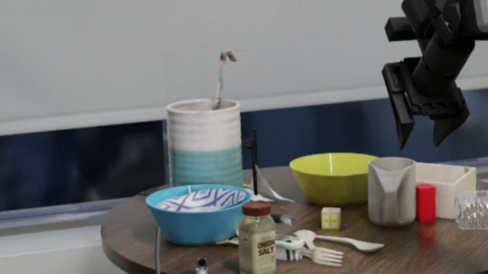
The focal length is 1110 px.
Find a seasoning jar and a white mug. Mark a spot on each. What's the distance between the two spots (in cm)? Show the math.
Seasoning jar: pixel (263, 229), depth: about 160.9 cm
White mug: pixel (398, 188), depth: about 182.9 cm
Difference across the image: about 24.4 cm
Depth difference = 182.9 - 160.9 = 22.0 cm
Total distance = sqrt(difference across the image^2 + depth difference^2) = sqrt(24.4^2 + 22.0^2) = 32.9 cm
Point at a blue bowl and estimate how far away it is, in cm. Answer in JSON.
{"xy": [187, 224], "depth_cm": 175.9}
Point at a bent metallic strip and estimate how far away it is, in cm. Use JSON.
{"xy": [224, 59], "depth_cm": 201.5}
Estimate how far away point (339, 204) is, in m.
1.983
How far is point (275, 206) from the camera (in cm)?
200.8
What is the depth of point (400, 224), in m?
1.840
